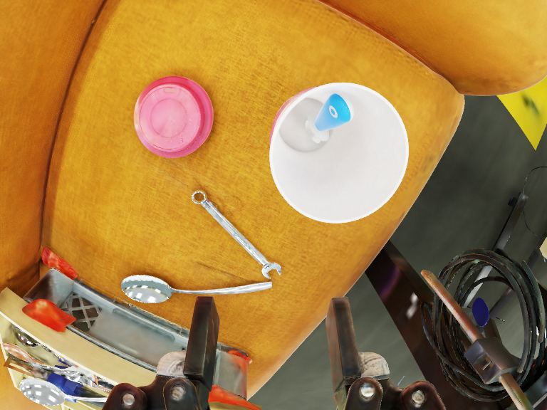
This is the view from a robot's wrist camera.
(1) Could you estimate how far the spoon at (x=73, y=374) is from the camera? No need to be exact. Use a full sentence.
Solution: Judging by eye, the spoon at (x=73, y=374) is 12 in from the camera.
(2) Determine the axial distance between the fingertips and the wrench at (x=241, y=240). No need to be exact. Use a full sentence.
Solution: Along the gripper's pointing direction, the wrench at (x=241, y=240) lies ahead of the fingertips by 8 in.
(3) From the wrist camera view, is the wrench at (x=241, y=240) on the gripper's left side? (Y/N)
Solution: Y.
(4) From the tips of the fingers, how far is it to the coiled cable at (x=448, y=369)? No need to be exact. Use a full sentence.
Solution: Distance from the claw tips to the coiled cable at (x=448, y=369) is estimated at 11 in.
(5) Does the spot at (x=399, y=156) appear on the left or right relative to the tool tip? Tell me briefly.
Solution: Measured against the claw, the spot at (x=399, y=156) lies right.
(6) Distance of the spot at (x=135, y=227) from the gripper fingertips? No need to be exact. Use a full sentence.
Solution: The distance from the fingertips to the spot at (x=135, y=227) is 12 in.
(7) What lateral offset separates the spoon at (x=73, y=374) from the gripper's fingertips? No need to be exact. Use a full sentence.
Solution: The lateral move that lines the hand up with the spoon at (x=73, y=374) is 12 in left.
(8) In this image, is the spot at (x=105, y=40) less than 8 in from the tips of the fingers? (Y/N)
Solution: N.
